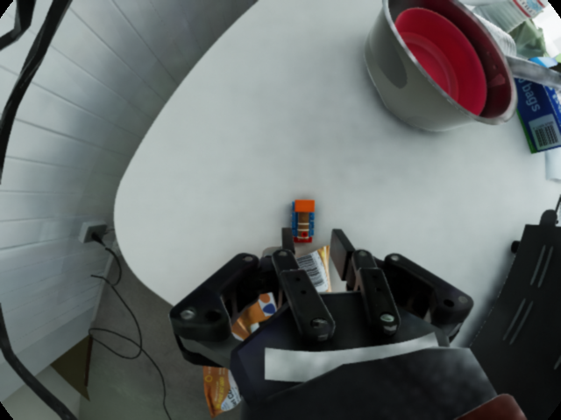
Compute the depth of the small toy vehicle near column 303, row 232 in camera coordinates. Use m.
The depth is 0.180 metres.
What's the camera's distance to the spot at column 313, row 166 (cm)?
19.5 centimetres, roughly.
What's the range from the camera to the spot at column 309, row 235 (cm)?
I'd say 19.1 centimetres.
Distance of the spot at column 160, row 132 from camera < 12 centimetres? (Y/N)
N
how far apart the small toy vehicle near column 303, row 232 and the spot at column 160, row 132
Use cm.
Around 15.7 centimetres.
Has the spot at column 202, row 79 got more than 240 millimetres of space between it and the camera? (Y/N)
N
